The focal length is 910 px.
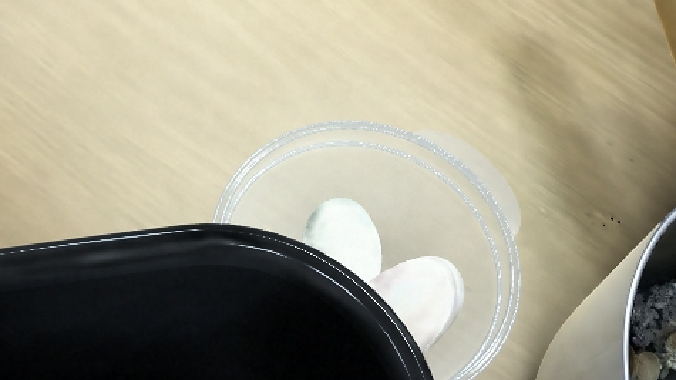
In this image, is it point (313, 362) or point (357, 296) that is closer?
point (357, 296)

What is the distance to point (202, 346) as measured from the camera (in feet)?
0.593

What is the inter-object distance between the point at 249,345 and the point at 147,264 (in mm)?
39

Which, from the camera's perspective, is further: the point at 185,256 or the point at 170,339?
the point at 170,339

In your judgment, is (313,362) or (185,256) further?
(313,362)

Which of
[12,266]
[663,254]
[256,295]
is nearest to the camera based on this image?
[12,266]

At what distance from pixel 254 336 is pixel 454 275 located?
12.8 cm

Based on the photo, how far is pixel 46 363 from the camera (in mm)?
170

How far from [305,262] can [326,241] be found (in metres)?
0.143

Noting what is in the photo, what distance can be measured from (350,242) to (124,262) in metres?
0.150

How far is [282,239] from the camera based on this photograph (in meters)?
0.150

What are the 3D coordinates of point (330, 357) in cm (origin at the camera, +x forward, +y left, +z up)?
(16.4, 0.1, -3.0)

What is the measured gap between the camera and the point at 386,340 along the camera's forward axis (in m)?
0.145

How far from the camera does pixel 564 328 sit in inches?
12.52

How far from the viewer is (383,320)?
146 millimetres

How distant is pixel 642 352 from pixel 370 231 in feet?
0.378

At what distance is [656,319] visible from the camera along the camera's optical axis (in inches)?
13.63

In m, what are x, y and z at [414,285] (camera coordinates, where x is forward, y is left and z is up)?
(0.281, -0.024, -0.029)

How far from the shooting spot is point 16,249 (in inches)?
5.51

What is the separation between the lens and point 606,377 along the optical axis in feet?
0.837

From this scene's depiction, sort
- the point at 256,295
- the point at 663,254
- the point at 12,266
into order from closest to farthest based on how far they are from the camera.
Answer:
the point at 12,266 → the point at 256,295 → the point at 663,254

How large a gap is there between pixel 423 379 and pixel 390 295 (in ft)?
0.452

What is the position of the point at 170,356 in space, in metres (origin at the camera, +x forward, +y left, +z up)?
(0.182, 0.034, -0.034)
